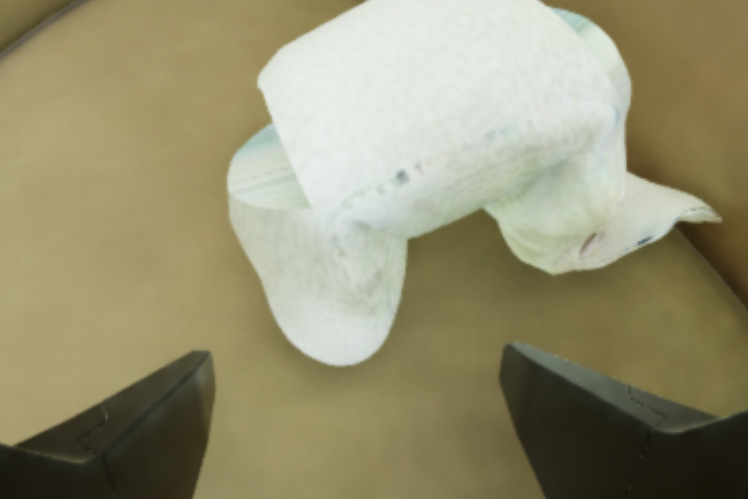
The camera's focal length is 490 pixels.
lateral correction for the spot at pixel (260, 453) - Left
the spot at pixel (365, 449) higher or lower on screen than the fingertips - Lower
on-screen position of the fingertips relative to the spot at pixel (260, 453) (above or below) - Above
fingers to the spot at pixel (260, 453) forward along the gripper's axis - 28 millimetres
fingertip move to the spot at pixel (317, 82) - 9 millimetres to the left, 63 millimetres up, 6 millimetres forward
